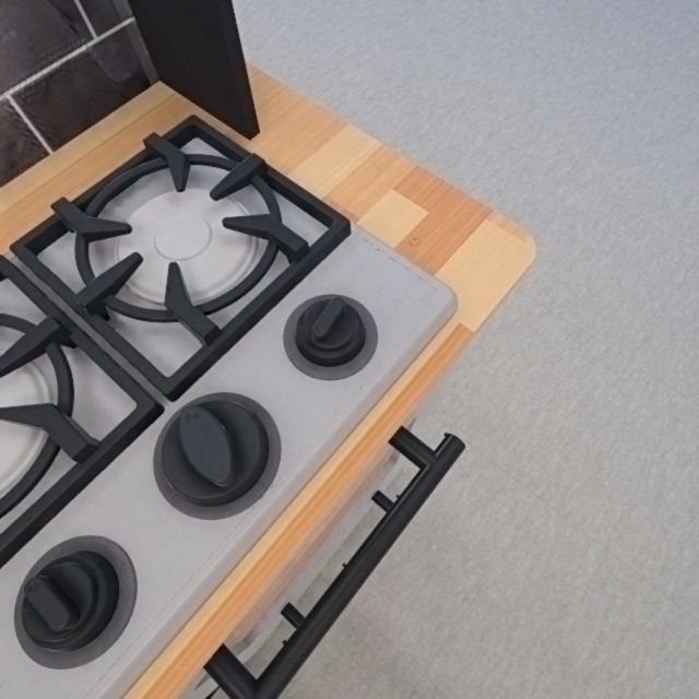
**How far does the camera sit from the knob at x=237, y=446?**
approx. 8.2 inches

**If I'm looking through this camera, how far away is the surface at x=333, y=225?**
approx. 10.2 inches

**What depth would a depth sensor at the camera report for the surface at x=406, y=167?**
approx. 12.0 inches

